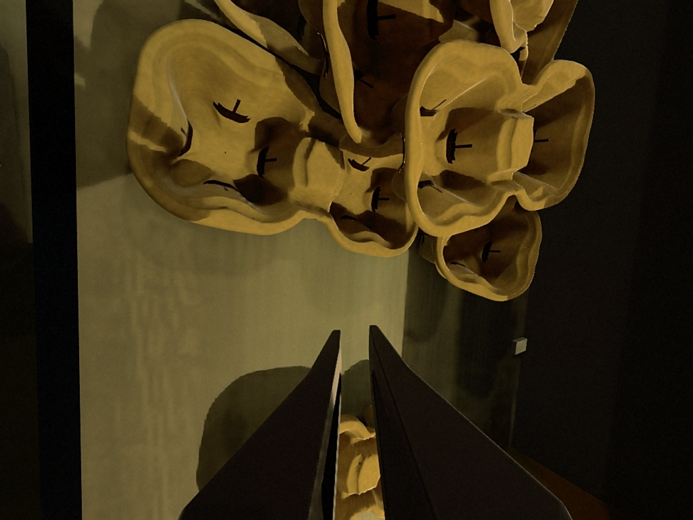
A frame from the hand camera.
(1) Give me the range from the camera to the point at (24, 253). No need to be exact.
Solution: Somewhere near 25 inches.
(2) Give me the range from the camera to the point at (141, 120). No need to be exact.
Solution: Somewhere near 6 inches.
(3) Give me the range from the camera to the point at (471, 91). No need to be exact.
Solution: Somewhere near 8 inches.
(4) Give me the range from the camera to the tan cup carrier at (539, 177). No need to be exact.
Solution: Somewhere near 11 inches.
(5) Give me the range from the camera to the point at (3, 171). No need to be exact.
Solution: Somewhere near 22 inches.
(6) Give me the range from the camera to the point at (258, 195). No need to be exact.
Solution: Somewhere near 9 inches.
